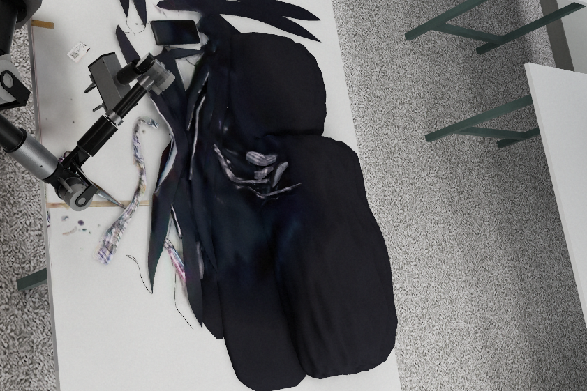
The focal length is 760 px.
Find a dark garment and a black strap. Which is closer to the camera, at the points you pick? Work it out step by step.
Dark garment: at (260, 332), depth ~ 229.6 cm
Black strap: at (238, 8), depth ~ 261.2 cm
Compare the depths: 229.6 < 261.2
Answer: dark garment
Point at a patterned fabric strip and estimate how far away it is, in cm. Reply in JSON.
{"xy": [110, 237], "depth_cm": 208.8}
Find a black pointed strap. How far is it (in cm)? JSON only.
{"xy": [158, 231], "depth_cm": 218.2}
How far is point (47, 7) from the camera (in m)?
2.173
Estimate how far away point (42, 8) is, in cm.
216.3
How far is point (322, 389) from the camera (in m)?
2.391
